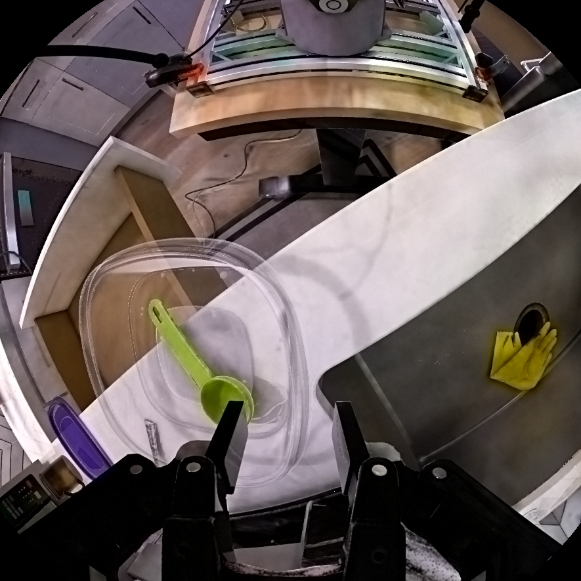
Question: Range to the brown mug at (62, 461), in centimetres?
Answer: 26.7 centimetres

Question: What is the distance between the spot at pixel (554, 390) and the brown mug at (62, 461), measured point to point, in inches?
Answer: 40.8 inches

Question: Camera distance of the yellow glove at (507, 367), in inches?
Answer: 13.1 inches

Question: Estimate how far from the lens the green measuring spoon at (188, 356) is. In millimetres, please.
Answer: 161 millimetres

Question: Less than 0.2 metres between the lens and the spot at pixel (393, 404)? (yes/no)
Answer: No

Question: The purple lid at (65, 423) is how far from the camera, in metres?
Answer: 0.248 metres

